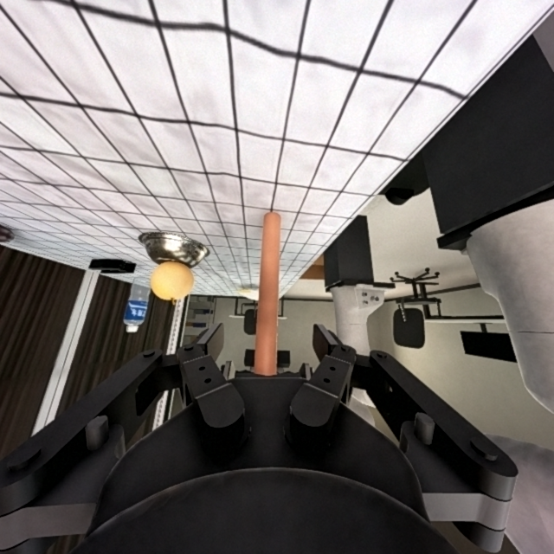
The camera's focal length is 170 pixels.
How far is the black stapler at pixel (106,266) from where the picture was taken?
Around 18.0 inches
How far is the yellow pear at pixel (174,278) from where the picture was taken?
Around 12.4 inches
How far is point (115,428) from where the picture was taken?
Around 2.4 inches
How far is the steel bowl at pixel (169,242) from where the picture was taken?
Around 12.5 inches
